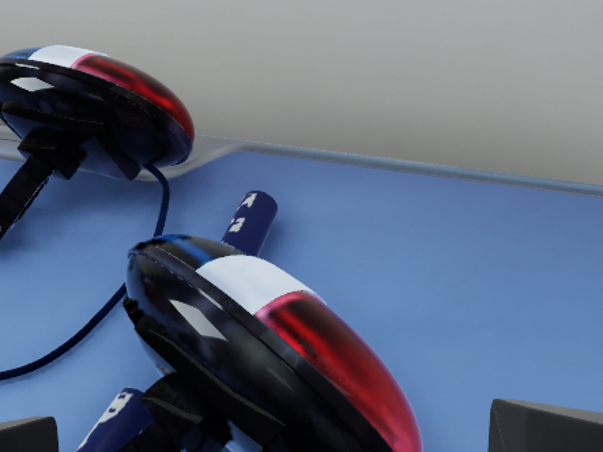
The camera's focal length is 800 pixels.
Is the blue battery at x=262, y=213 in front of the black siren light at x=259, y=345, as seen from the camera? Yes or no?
No.
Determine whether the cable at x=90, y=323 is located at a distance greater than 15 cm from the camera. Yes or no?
Yes.
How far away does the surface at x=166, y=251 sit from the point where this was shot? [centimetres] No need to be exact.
21 cm.
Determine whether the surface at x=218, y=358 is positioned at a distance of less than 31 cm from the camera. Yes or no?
Yes.
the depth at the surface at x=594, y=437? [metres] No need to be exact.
0.07 m.
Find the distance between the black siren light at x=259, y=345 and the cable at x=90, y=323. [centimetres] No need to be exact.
10 cm.
